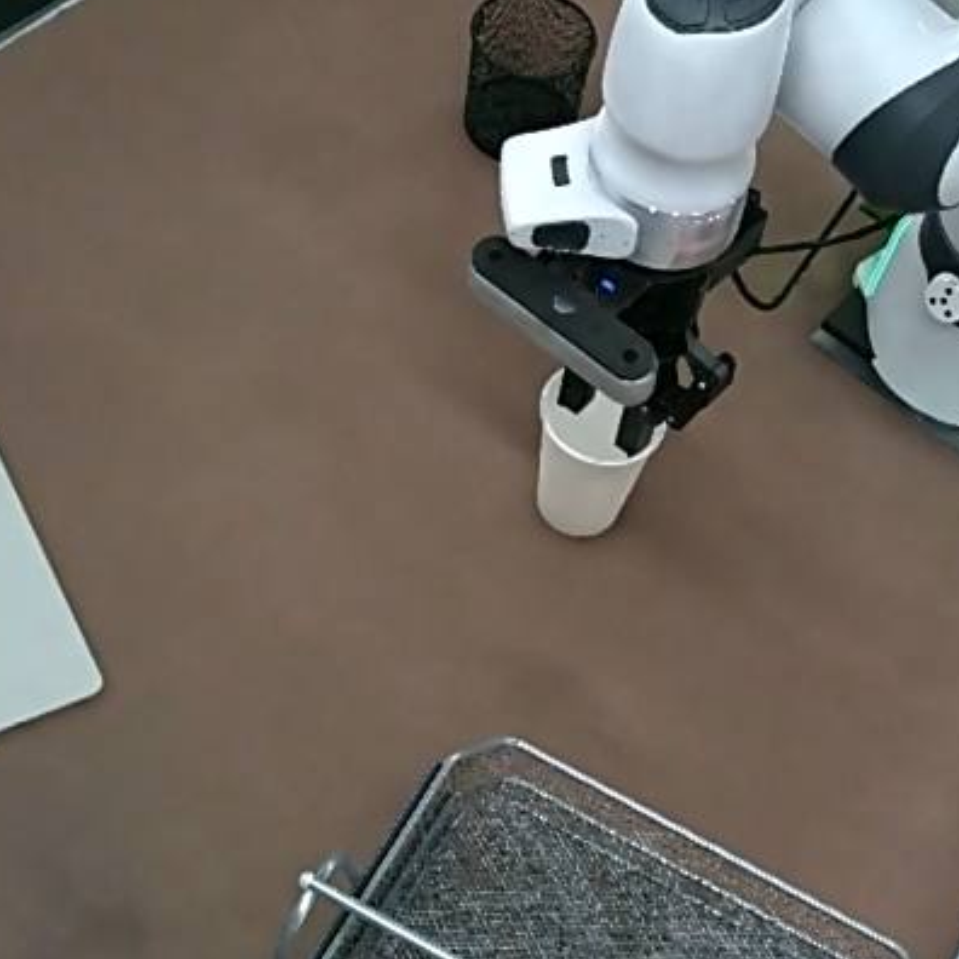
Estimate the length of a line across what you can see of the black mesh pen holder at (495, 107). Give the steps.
True size ≈ 8.2 cm
Edges: (470, 71), (586, 80)
Apparent size = √((586 − 470)² + (80 − 71)²) = 116 px
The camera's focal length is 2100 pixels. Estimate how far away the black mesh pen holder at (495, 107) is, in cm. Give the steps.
Distance from the camera = focal length × true size / apparent size = 2100 × 8.2 / 116 = 148.4 cm
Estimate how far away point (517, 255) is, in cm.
112.3
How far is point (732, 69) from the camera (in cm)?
100.5
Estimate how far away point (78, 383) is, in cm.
135.5
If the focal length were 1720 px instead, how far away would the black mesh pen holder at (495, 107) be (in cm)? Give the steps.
Distance from the camera = focal length × true size / apparent size = 1720 × 8.2 / 116 = 121.6 cm
